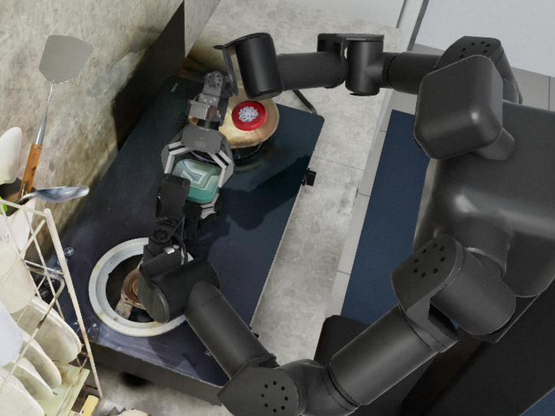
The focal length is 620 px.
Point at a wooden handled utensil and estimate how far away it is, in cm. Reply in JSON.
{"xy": [69, 64], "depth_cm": 92.4}
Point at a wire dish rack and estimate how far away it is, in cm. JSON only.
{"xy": [62, 258], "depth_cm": 81.8}
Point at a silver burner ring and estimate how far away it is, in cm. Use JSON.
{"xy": [122, 248], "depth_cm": 122.0}
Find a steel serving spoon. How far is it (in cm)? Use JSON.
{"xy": [66, 190], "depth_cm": 93.7}
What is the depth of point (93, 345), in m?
1.154
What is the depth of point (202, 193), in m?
1.236
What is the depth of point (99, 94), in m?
1.333
